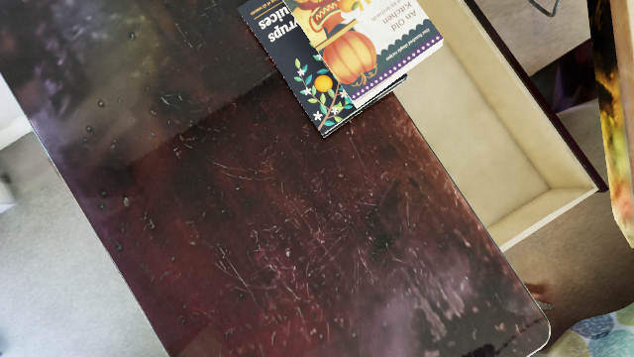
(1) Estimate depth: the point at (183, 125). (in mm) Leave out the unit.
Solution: 547
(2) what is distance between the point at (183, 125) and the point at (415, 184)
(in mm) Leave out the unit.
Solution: 353
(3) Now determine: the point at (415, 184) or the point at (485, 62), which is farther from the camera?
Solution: point at (485, 62)
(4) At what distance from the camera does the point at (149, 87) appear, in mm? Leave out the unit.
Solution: 553
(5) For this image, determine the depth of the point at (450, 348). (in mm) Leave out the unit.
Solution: 515
